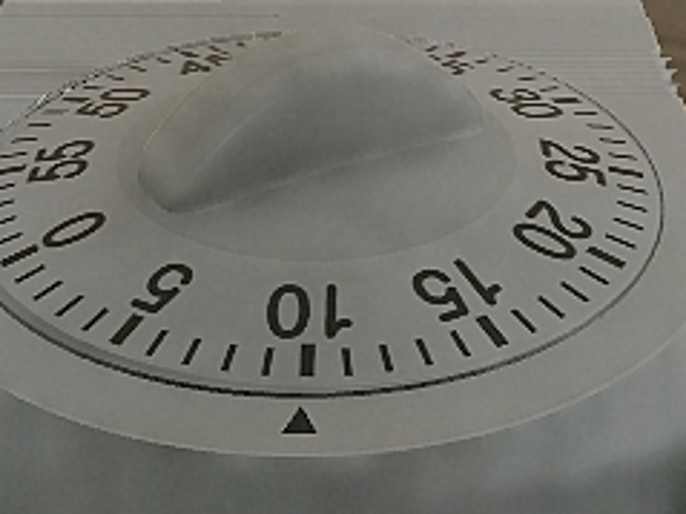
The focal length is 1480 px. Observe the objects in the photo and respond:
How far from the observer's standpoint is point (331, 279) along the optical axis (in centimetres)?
12.0

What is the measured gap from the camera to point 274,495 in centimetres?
10.8

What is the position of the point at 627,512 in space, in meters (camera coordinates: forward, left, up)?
(0.119, -0.023, -0.020)

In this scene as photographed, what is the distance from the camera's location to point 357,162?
133 mm

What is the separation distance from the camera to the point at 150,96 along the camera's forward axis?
14.8 centimetres

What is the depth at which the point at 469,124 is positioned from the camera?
0.455ft

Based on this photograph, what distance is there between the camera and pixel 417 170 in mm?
133

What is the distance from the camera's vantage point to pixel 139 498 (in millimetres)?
110

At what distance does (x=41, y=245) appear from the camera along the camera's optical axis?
0.127 meters

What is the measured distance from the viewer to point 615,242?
5.04 inches
